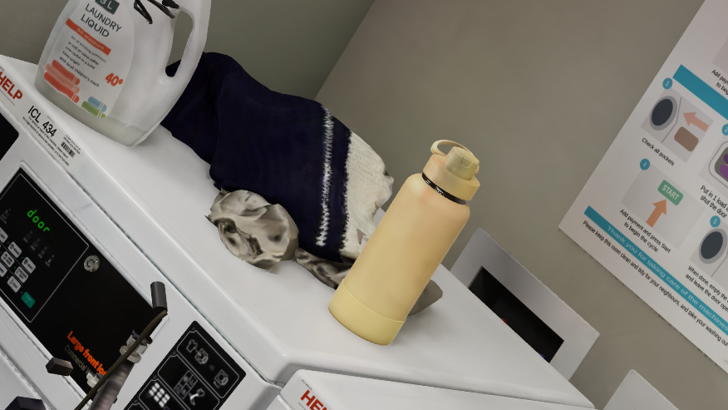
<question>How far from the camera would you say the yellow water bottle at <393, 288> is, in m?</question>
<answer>2.81</answer>
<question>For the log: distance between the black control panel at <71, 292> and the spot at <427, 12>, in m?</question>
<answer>0.97</answer>
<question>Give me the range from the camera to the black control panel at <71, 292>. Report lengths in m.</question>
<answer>2.81</answer>
